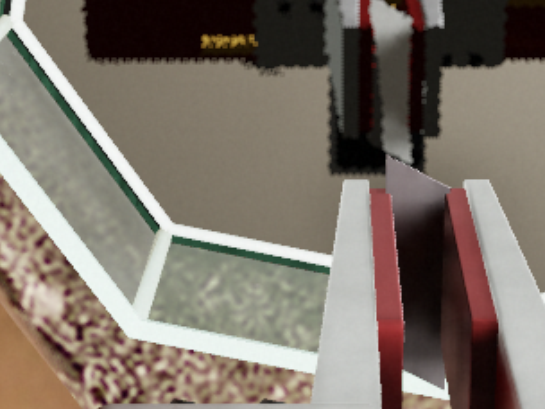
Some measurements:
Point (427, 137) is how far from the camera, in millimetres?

223 millimetres.

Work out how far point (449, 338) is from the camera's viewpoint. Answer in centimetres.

17.0 centimetres.

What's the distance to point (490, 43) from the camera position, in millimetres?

216 millimetres.

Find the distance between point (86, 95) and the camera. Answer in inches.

8.8 inches.

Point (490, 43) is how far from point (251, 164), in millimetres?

47 millimetres.

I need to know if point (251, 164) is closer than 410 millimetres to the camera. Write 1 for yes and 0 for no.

1

